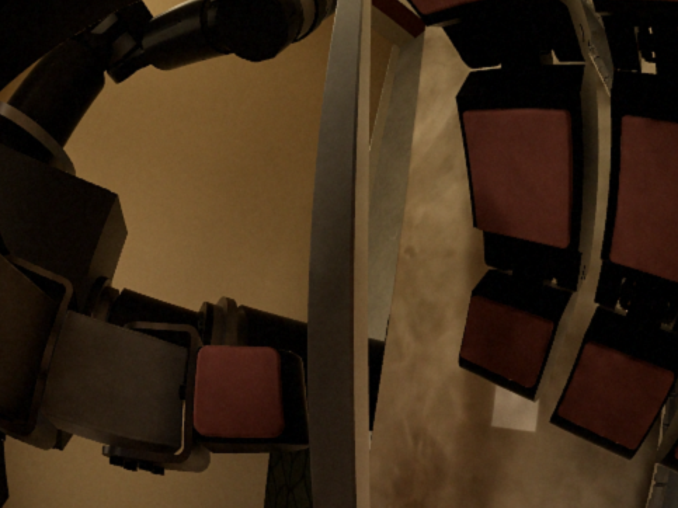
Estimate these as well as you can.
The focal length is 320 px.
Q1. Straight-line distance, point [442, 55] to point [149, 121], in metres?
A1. 1.733 m.

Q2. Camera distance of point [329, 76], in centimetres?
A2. 7.0 cm.

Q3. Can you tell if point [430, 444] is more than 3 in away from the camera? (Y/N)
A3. Y.

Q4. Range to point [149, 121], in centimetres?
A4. 146.0 cm.

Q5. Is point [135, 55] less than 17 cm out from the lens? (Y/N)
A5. N.

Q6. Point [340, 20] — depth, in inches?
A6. 3.0 in.

